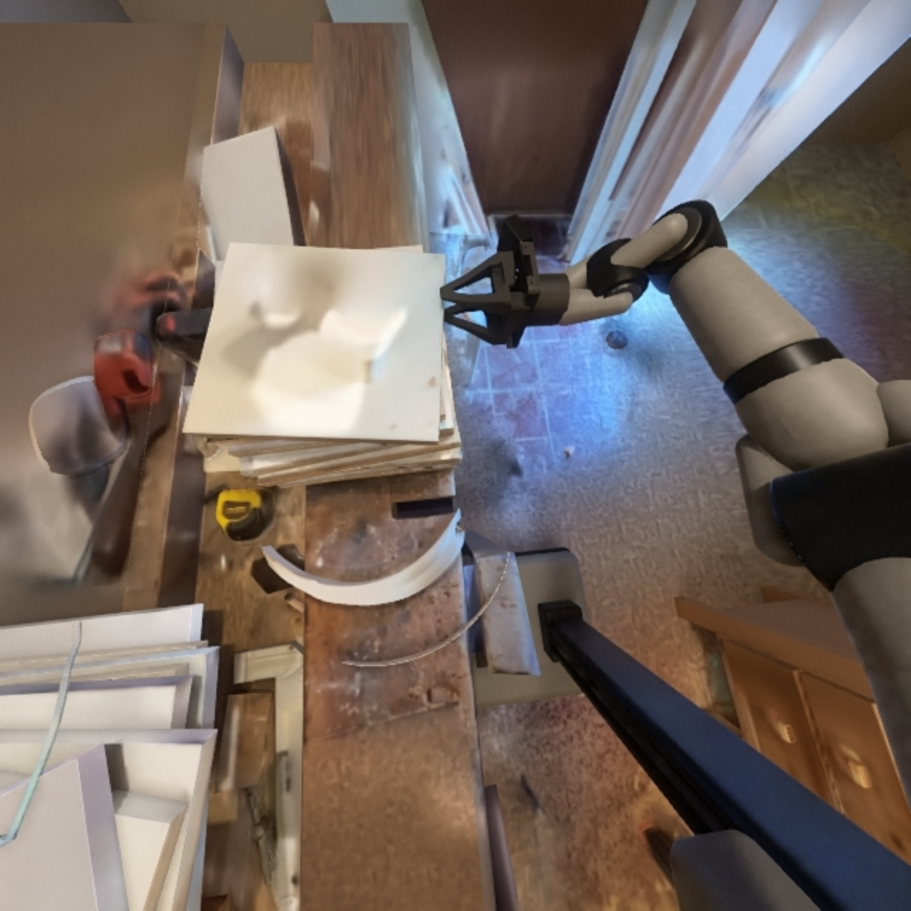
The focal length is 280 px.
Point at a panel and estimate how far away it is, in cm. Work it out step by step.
Position in the image: (312, 356)
Opposite edges: (205, 339), (442, 349)
Apparent span = sqrt((442 - 205)^2 + (349 - 339)^2) = 237 px
True span: about 26.2 cm
Depth = focal length * true span / apparent span = 280 * 26.2 / 237 = 31.0 cm
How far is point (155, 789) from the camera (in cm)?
25.0
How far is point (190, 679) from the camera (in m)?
0.298
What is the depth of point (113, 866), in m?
0.220
